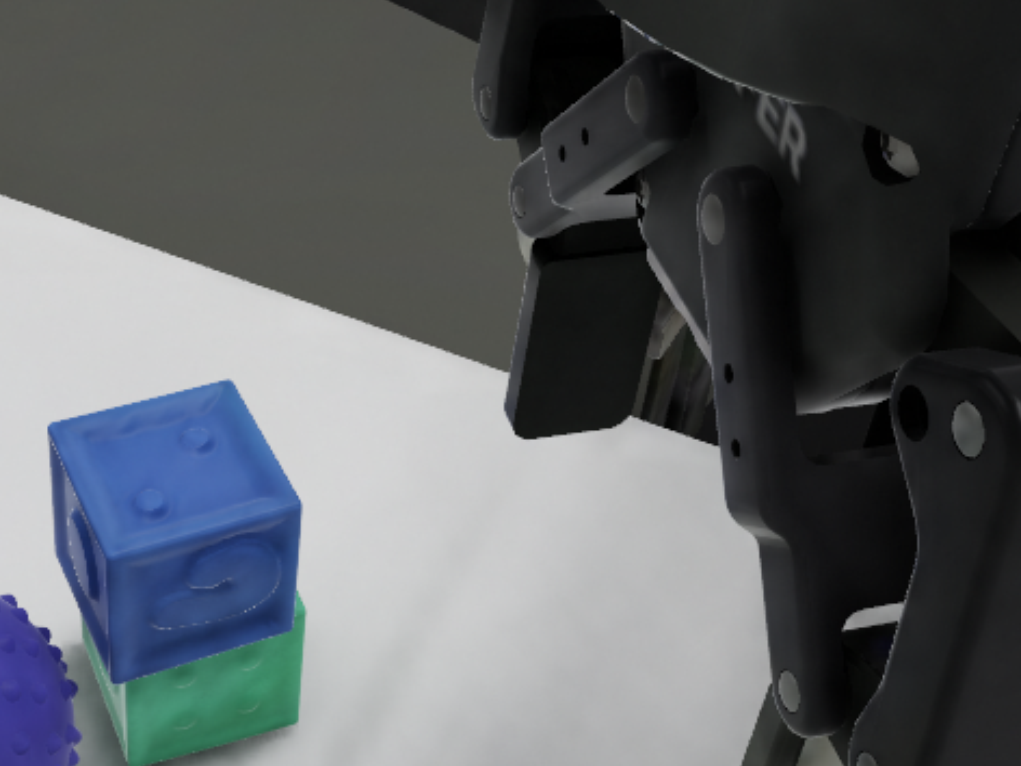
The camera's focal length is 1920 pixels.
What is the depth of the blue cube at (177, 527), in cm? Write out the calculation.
True size ≈ 7.4 cm
Edge pixels: (138, 400), (217, 653)
Size in the image = √((217 - 138)² + (653 - 400)²) = 265 px
Distance = focal length × true size / size in the image = 1920 × 7.4 / 265 = 53.6 cm
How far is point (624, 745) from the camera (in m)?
0.607
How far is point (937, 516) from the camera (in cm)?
19.5
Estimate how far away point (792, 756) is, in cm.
24.4
